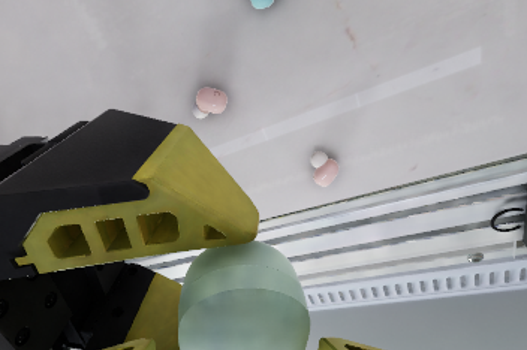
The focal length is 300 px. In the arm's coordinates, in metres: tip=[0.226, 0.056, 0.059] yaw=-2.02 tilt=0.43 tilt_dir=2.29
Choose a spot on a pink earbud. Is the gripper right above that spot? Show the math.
Pink earbud: at (202, 108)
Where the gripper would land: (238, 335)
Error right in the picture: about -0.046 m
Error up in the picture: about 0.020 m
Picture right, in the arm's axes = (cos(yaw), sin(yaw)) = (cos(-2.02), sin(-2.02)) = (-0.434, -0.901)
Picture up, in the arm's axes = (-sin(yaw), cos(yaw)) = (0.901, -0.434)
Move = error right * picture right + error up * picture up = -0.046 * (-0.434, -0.901) + 0.020 * (0.901, -0.434) = (0.038, 0.033) m
Goal = tip + move = (0.226, 0.056) + (0.038, 0.033) = (0.264, 0.089) m
Length of the move = sqrt(0.038^2 + 0.033^2) = 0.050 m
Lined up (within 0.02 m)? 0.050 >= 0.02, so no
